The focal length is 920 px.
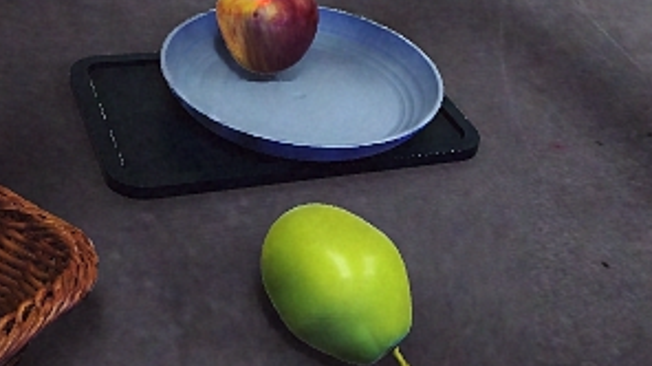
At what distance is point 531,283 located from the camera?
54.8 centimetres

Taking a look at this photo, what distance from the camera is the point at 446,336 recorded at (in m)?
0.50

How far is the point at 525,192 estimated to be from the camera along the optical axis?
62.6cm

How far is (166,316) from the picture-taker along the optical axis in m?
0.48

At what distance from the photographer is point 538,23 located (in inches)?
33.77

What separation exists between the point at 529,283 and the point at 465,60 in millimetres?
278

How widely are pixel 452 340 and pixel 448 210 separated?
119 millimetres

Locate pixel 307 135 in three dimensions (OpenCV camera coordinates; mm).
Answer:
(-12, -32, 619)

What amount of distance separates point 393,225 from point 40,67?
0.29m

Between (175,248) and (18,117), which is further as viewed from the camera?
(18,117)

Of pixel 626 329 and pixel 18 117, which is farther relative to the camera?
pixel 18 117

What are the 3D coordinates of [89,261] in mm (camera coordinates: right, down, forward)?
(-106, 35, 411)

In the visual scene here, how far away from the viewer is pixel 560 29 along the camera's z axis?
0.85 meters

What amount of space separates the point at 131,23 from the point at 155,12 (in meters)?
0.03

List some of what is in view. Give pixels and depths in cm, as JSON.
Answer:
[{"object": "green fruit", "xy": [362, 303], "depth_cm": 43.5}]

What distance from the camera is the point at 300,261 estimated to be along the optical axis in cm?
43.9

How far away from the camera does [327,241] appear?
0.44 metres
